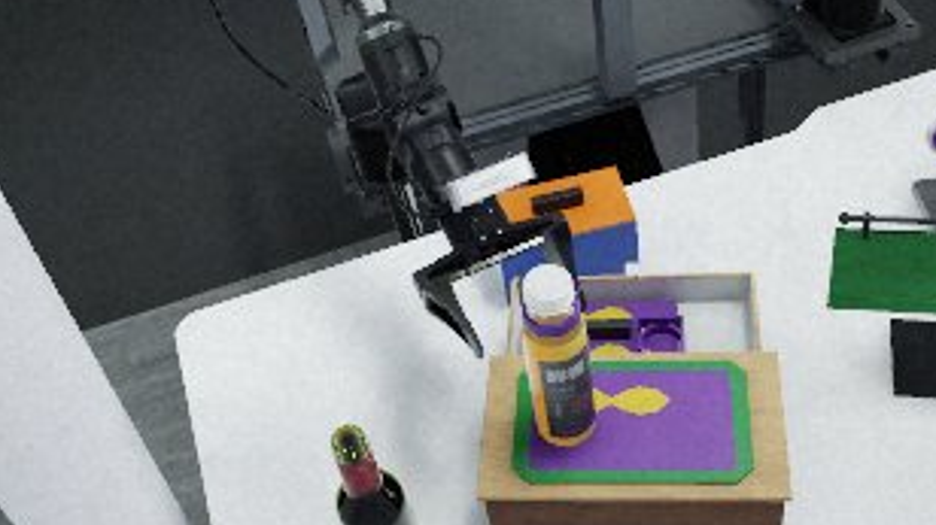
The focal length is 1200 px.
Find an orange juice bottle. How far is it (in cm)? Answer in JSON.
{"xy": [569, 371], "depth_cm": 96.9}
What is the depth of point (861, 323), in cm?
122.7
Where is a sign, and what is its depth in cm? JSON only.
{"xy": [910, 265], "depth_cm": 108.0}
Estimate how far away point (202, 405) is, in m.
1.274
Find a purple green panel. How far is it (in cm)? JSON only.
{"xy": [694, 411], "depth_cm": 105.6}
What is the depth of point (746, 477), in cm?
100.8
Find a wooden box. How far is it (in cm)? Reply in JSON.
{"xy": [736, 520], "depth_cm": 103.2}
